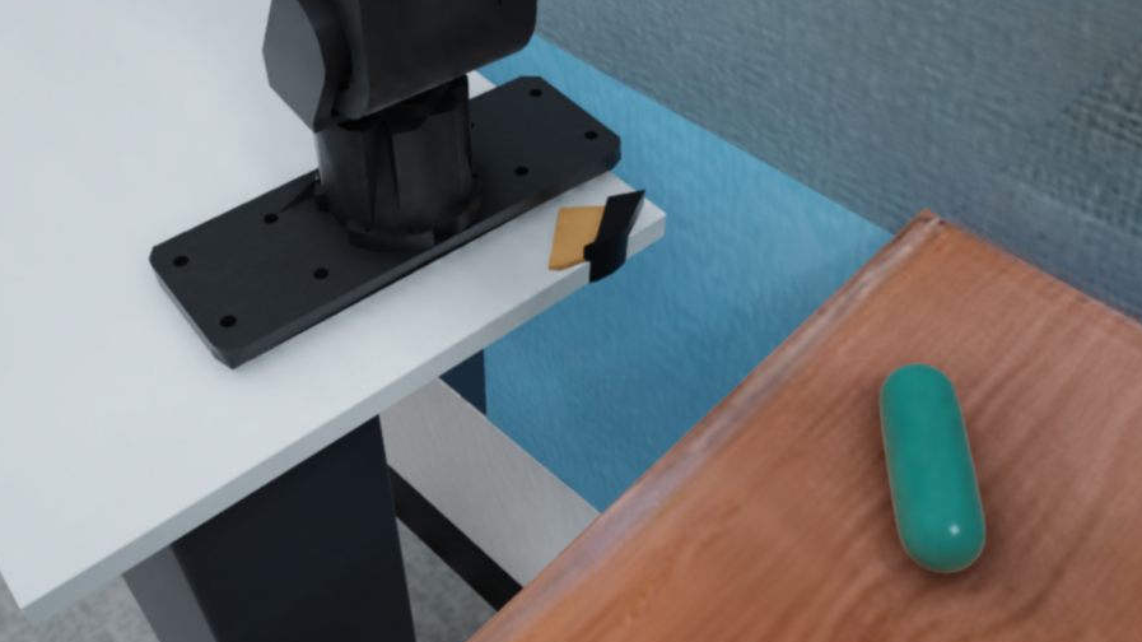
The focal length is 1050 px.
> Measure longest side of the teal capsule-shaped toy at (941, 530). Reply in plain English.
It's 0.068 meters long.
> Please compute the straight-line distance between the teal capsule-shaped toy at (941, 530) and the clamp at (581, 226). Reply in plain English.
Just about 0.198 meters.
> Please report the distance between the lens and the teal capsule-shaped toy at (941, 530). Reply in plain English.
Close to 0.303 meters.
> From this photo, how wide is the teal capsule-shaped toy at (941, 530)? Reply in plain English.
Close to 0.025 meters.
